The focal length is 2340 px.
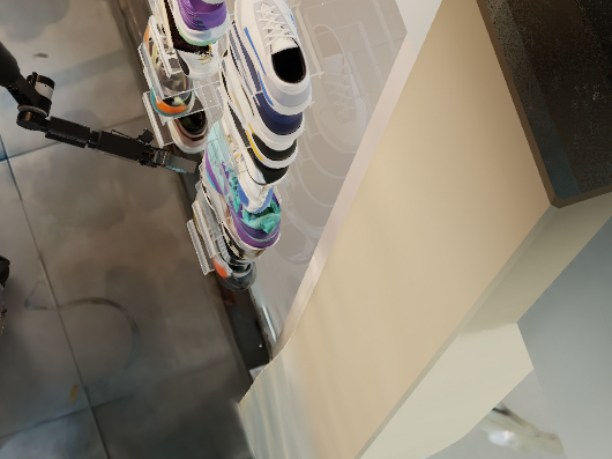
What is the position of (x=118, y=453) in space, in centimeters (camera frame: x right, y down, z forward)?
(-41.3, 49.4, 514.8)

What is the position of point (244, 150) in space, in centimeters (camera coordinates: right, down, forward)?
(-11.1, -14.1, 421.3)

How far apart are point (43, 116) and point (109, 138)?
145 mm

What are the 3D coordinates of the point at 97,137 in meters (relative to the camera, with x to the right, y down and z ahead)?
(-0.427, -0.189, 4.800)

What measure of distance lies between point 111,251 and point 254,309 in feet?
1.14

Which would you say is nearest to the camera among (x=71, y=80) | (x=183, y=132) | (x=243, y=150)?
(x=243, y=150)

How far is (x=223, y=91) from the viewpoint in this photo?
4.09 metres

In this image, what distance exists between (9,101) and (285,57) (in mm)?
1692

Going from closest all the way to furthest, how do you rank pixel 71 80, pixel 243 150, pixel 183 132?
pixel 243 150, pixel 183 132, pixel 71 80

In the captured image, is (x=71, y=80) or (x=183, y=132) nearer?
(x=183, y=132)

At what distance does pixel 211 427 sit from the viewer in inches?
203.99

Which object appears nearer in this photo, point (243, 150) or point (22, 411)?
point (243, 150)

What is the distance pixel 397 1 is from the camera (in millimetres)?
3003

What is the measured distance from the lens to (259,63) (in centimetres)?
372.6

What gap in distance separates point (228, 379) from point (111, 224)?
0.44 metres

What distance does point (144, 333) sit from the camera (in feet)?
17.12

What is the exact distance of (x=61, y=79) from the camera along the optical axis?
5.34m

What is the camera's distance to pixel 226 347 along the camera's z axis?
5228 millimetres

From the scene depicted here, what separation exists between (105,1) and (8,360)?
0.86 meters

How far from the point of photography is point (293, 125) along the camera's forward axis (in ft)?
12.64

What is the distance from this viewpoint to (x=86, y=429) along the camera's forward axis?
515.4 cm

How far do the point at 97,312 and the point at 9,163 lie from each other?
1.301 feet
